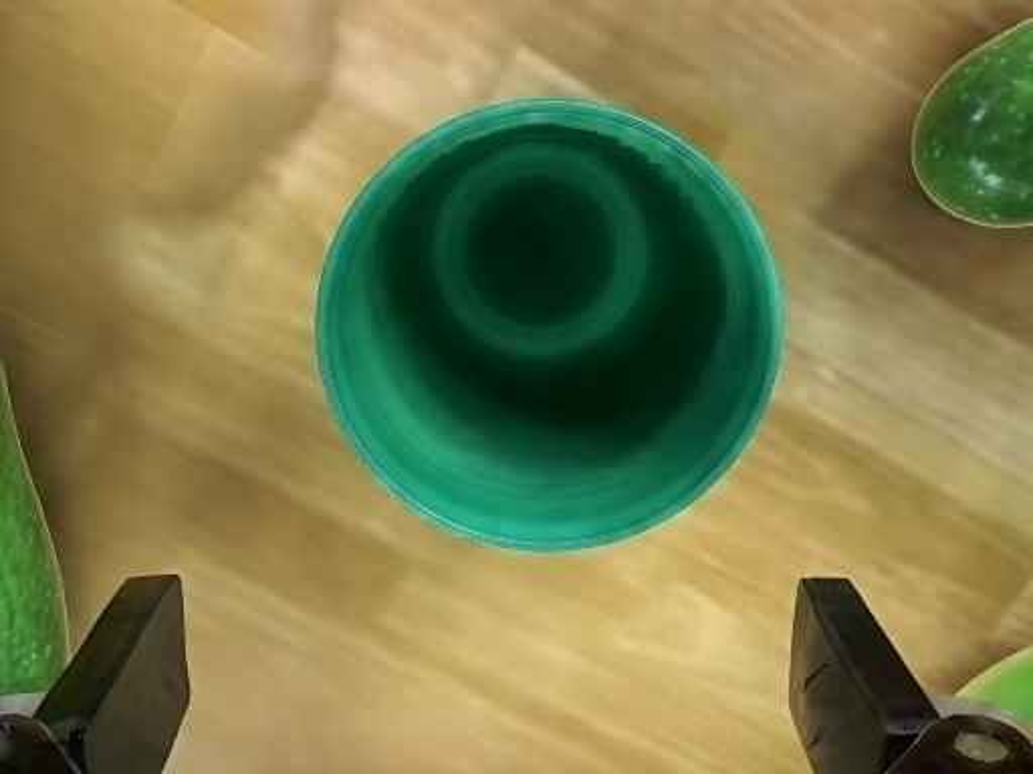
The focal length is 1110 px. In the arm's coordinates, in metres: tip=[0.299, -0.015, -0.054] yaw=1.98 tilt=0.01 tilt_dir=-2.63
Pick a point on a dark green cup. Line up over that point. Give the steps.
Dark green cup: pixel (549, 408)
Going straight down, the gripper lands at: (497, 543)
Error right in the picture ~ 0.009 m
Error up in the picture ~ 0.007 m
Picture right, in the arm's axes = (cos(yaw), sin(yaw)) = (cos(1.98), sin(1.98)) = (-0.398, 0.917)
Picture up, in the arm's axes = (-sin(yaw), cos(yaw)) = (-0.917, -0.398)
Move = error right * picture right + error up * picture up = 0.009 * (-0.398, 0.917) + 0.007 * (-0.917, -0.398) = (-0.010, 0.005) m
New position = tip + move = (0.299, -0.015) + (-0.010, 0.005) = (0.289, -0.010) m
Distance to move = sqrt((-0.010)**2 + 0.005**2) = 0.011 m
Lined up to begin with (within 0.02 m)? 0.011 < 0.02, so yes
